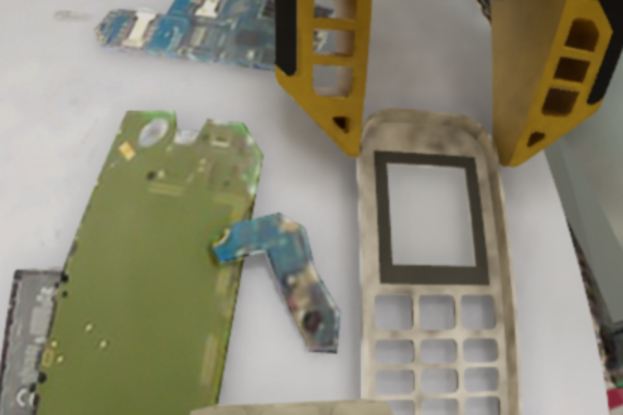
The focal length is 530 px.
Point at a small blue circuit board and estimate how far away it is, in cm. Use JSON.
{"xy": [291, 241], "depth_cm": 16.2}
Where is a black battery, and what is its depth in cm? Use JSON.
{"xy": [20, 387], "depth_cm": 14.6}
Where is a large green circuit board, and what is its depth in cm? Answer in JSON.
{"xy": [172, 191], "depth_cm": 16.7}
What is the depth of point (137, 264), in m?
0.16
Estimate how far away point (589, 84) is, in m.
0.14
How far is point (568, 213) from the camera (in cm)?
20.1
